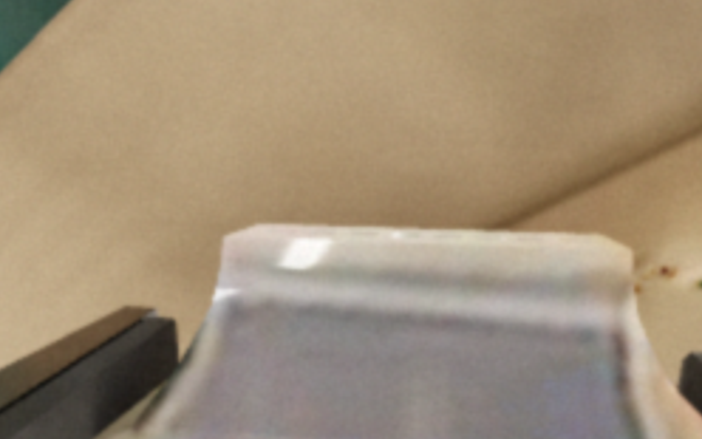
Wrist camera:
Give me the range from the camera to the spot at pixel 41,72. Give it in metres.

0.084 m

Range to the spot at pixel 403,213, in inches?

3.5 in

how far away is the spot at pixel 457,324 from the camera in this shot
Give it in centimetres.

5.9 cm

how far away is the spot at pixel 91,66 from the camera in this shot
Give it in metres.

0.083 m

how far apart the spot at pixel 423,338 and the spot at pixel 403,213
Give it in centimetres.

3.1 cm

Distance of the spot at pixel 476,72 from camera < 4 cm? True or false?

False

